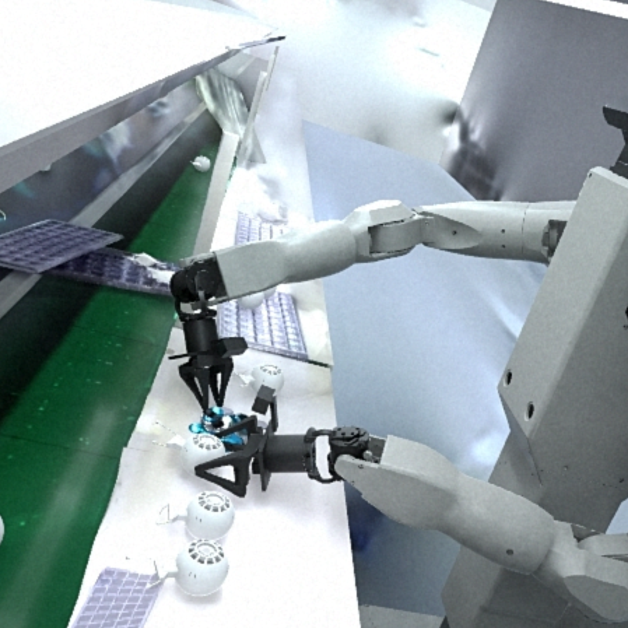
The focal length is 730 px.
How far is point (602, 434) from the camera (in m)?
1.178
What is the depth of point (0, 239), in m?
1.664
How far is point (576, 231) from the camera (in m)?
1.180
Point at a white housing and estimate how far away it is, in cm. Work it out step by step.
Pixel: (193, 451)
Opposite edges: (180, 460), (208, 433)
Apparent span = sqrt((208 - 180)**2 + (460 - 433)**2) = 39 px
Physical span ~ 5.6 cm
Depth = focal length * physical span / apparent span = 730 * 5.6 / 39 = 104.8 cm
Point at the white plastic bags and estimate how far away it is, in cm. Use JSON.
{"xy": [267, 213], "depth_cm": 257.1}
